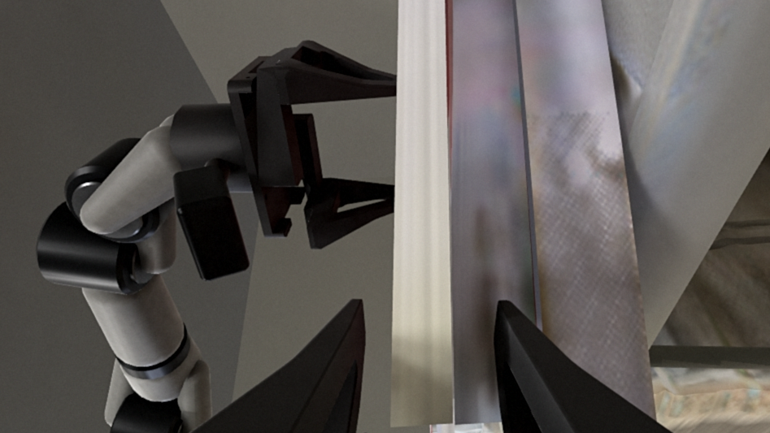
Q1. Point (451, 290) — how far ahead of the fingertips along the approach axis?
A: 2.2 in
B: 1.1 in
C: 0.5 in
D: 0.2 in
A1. B

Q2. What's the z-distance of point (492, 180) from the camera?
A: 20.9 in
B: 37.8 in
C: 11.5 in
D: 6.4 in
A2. D

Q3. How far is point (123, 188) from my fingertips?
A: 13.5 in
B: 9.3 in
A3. B

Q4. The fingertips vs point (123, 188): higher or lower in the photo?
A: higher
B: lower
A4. B

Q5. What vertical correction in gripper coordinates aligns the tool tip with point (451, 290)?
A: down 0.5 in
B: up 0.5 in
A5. A

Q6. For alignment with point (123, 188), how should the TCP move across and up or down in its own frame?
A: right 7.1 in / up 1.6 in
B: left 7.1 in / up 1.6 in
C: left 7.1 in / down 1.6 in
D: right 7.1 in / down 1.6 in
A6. C

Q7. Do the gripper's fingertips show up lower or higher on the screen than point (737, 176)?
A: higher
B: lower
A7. B

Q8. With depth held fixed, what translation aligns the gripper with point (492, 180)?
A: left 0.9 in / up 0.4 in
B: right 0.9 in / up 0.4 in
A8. B

